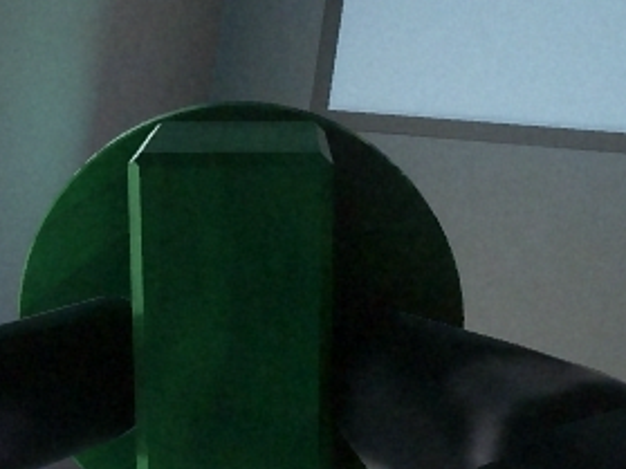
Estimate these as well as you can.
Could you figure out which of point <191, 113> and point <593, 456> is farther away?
Point <191, 113>
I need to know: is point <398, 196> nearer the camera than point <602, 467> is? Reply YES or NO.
NO
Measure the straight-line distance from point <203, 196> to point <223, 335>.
~1.1 cm
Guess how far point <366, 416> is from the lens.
~9.5 cm
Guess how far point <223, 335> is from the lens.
~9.5 cm
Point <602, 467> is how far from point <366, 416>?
~2.5 cm
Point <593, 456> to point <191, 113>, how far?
~5.1 cm
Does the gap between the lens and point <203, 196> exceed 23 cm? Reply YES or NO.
NO
